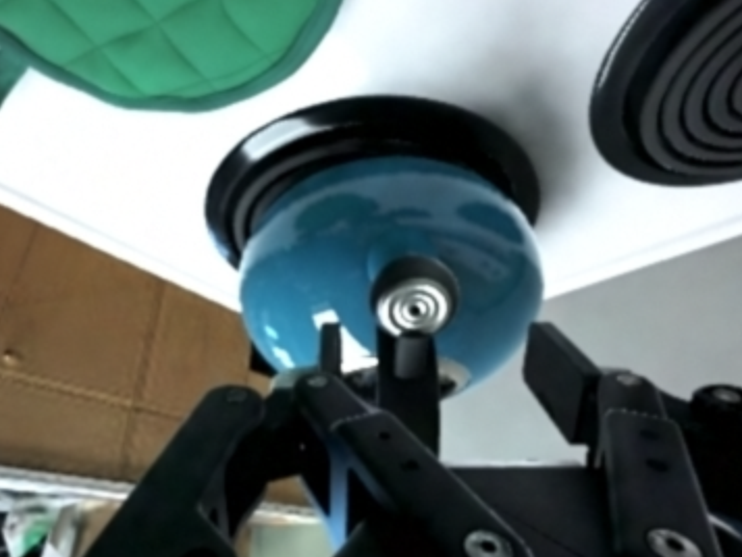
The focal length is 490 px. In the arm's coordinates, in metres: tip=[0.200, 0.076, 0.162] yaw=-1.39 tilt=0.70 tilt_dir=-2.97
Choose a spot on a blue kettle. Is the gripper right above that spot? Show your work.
Blue kettle: at (398, 248)
Spot straight below the gripper: (399, 52)
Gap right in the image ~ -0.004 m
Gap up in the image ~ -0.032 m
Image right, in the arm's axes = (cos(yaw), sin(yaw)) = (cos(-1.39), sin(-1.39)) = (0.180, -0.984)
Image up, in the arm's axes = (-sin(yaw), cos(yaw)) = (0.984, 0.180)
Move = gap right * image right + gap up * image up = -0.004 * (0.180, -0.984) + (-0.032) * (0.984, 0.180) = (-0.032, -0.002) m
Target = tip + move = (0.200, 0.076) + (-0.032, -0.002) = (0.168, 0.074) m
Distance to move = sqrt((-0.032)**2 + (-0.002)**2) = 0.032 m
Lined up (within 0.02 m)? 0.032 >= 0.02, so no
